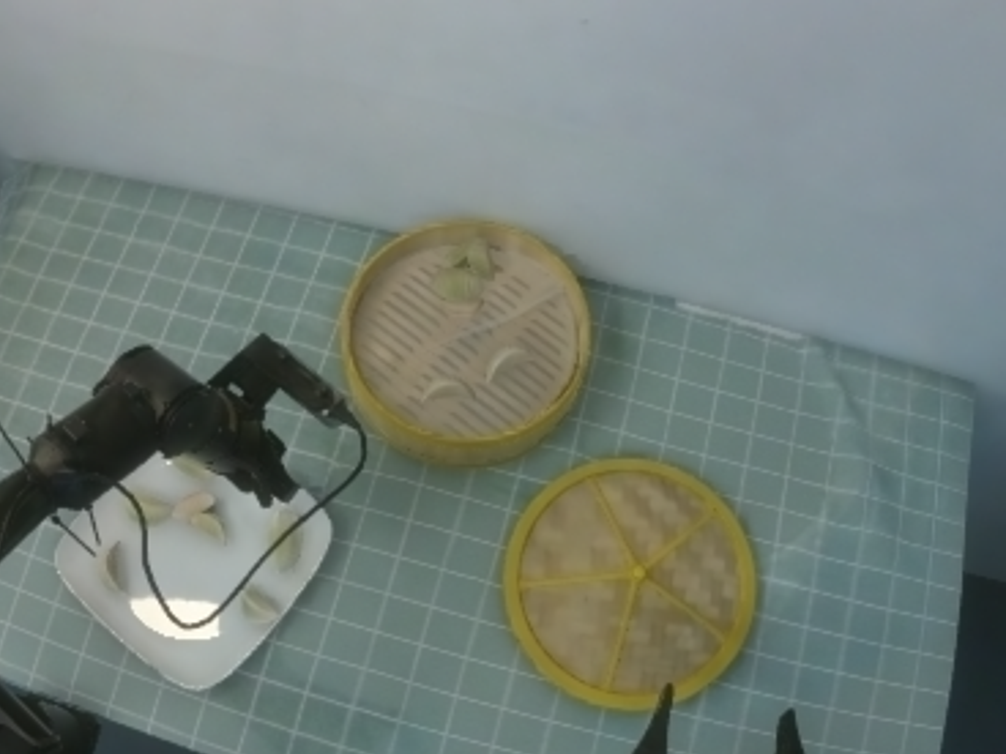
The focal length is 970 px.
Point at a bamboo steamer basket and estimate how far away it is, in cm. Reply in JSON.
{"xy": [474, 446], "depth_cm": 94.7}
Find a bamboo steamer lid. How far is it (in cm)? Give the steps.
Location: (613, 575)
Endpoints: (503, 584), (757, 584)
Span in pixels = 757 - 503 = 254 px
Real span ~ 25.9 cm
Depth = focal length * real span / span in pixels = 970 * 25.9 / 254 = 98.9 cm
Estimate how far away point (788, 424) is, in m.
1.03
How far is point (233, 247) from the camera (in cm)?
109.6
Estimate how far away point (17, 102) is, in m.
1.02
